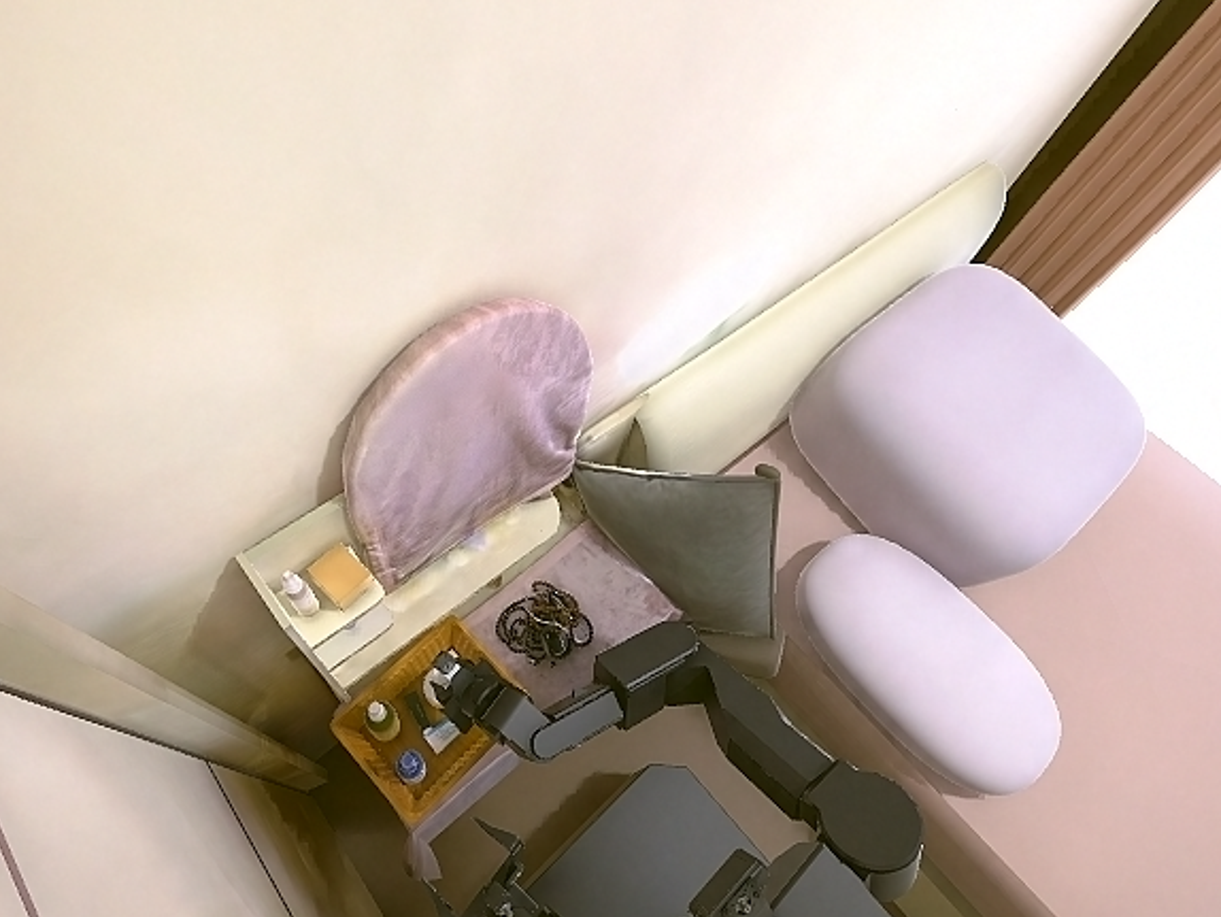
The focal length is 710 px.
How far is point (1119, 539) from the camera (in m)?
1.84
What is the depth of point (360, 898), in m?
1.56
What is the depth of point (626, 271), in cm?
103.8
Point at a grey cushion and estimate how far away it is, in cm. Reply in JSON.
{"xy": [668, 520], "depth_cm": 128.9}
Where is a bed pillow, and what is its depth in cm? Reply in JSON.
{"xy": [962, 732], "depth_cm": 140.7}
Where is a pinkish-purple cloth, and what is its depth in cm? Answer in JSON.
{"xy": [481, 390], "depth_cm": 89.5}
